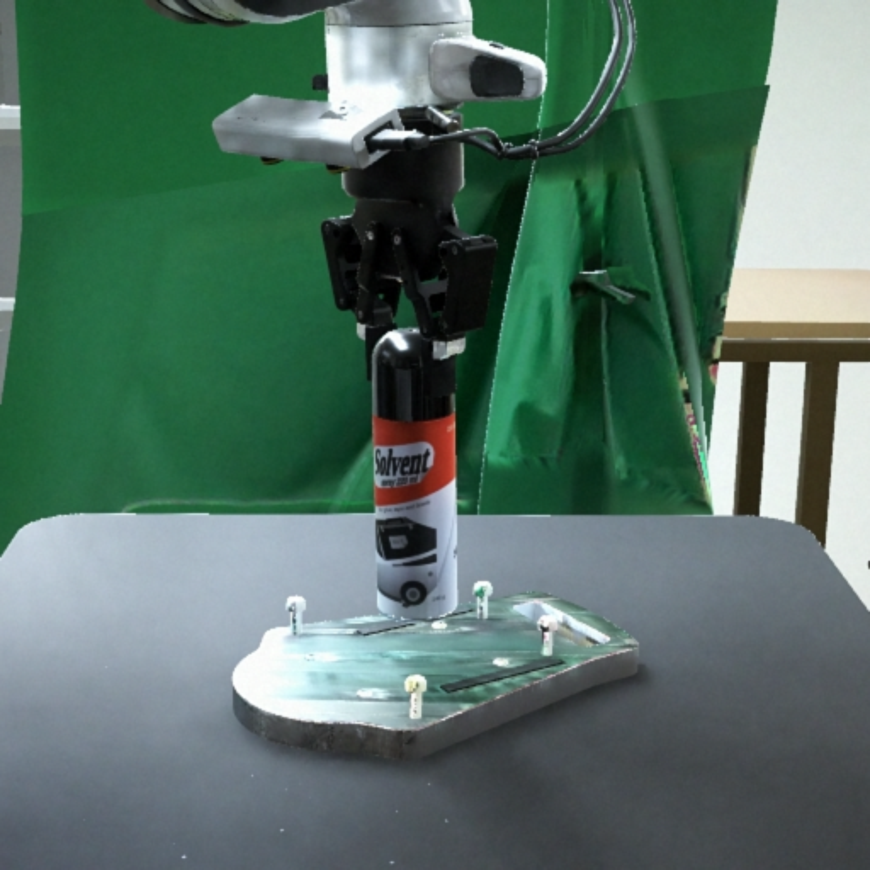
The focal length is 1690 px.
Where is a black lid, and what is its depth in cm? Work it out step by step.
Pixel: (393, 367)
Edge pixels: (413, 328), (413, 420)
Apparent span = 420 − 328 = 92 px
Physical span ≈ 5.8 cm
Distance = focal length × physical span ÷ apparent span = 1690 × 5.8 ÷ 92 = 106.5 cm
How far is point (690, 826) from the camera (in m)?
0.964
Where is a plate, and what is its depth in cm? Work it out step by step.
Pixel: (425, 712)
Edge pixels: (233, 688), (638, 655)
Apparent span = √((638 − 233)² + (688 − 655)²) = 406 px
Physical span ≈ 27.8 cm
Distance = focal length × physical span ÷ apparent span = 1690 × 27.8 ÷ 406 = 115.7 cm
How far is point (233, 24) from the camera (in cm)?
99.9
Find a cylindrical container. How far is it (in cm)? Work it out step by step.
Pixel: (427, 449)
Edge pixels: (413, 421), (417, 623)
Apparent span = √((417 − 413)² + (623 − 421)²) = 202 px
Physical span ≈ 13.4 cm
Distance = focal length × physical span ÷ apparent span = 1690 × 13.4 ÷ 202 = 112.1 cm
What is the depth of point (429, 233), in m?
1.011
